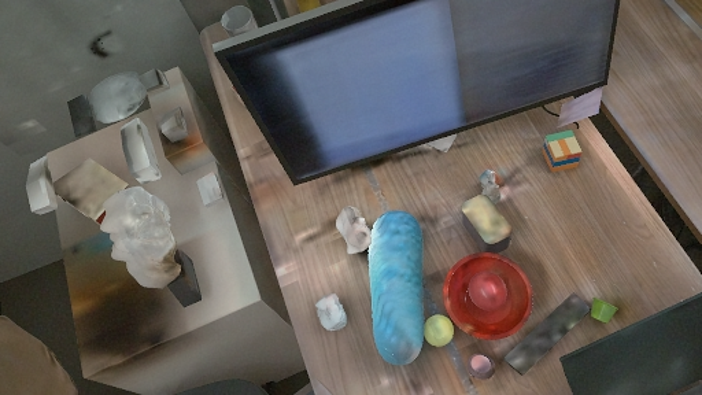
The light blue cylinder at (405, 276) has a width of 10 cm.
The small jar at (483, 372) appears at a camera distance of 105 cm.
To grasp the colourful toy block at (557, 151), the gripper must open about 7 cm.
